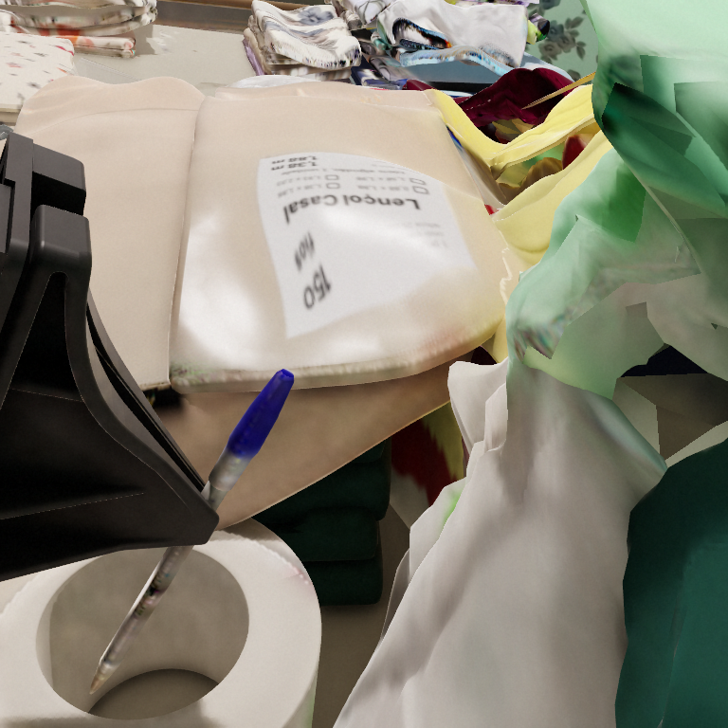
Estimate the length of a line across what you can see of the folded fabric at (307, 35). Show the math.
Physical span ~ 14.7 cm
Endpoints: (262, 33), (357, 39)
Span in the image = sqrt((357 - 262)**2 + (39 - 33)**2) = 95 px
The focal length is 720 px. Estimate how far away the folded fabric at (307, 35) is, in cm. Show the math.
Depth = focal length * physical span / span in the image = 720 * 14.7 / 95 = 111.4 cm
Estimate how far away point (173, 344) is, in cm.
29.7
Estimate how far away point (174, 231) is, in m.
0.340
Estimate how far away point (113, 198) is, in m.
0.350
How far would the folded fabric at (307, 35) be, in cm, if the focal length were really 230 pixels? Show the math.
Depth = focal length * physical span / span in the image = 230 * 14.7 / 95 = 35.6 cm
